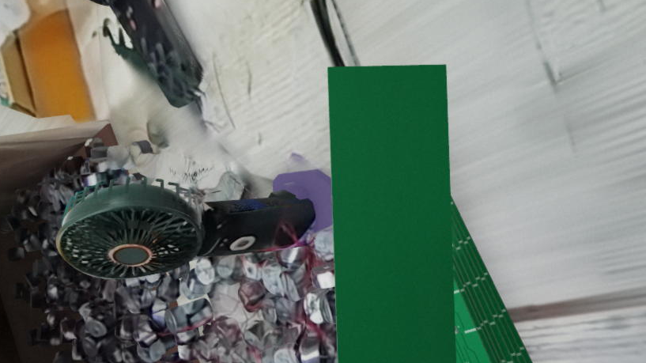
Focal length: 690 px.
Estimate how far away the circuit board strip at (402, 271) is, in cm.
18.0
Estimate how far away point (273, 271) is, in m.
0.54
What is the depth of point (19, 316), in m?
1.09
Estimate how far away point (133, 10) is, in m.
0.60
